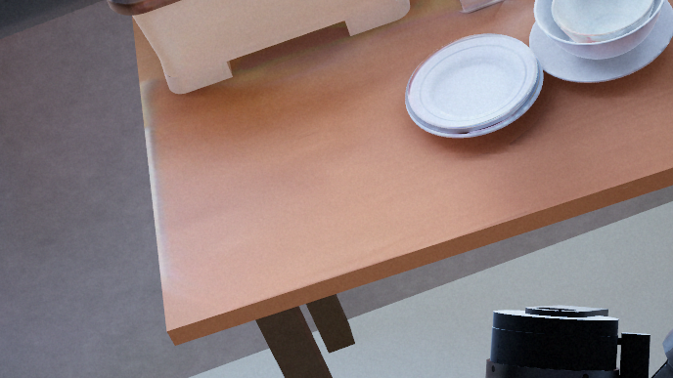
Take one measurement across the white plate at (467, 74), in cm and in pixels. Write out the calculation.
True size ≈ 14.7 cm
Edges: (412, 111), (531, 51)
Apparent size = √((531 - 412)² + (111 - 51)²) = 133 px
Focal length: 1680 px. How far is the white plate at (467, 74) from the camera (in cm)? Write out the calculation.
Depth = focal length × true size / apparent size = 1680 × 14.7 / 133 = 185.7 cm
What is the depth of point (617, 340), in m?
0.980
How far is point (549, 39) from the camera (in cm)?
188.0
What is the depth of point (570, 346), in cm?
95.3
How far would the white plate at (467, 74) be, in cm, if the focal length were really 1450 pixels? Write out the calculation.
Depth = focal length × true size / apparent size = 1450 × 14.7 / 133 = 160.3 cm
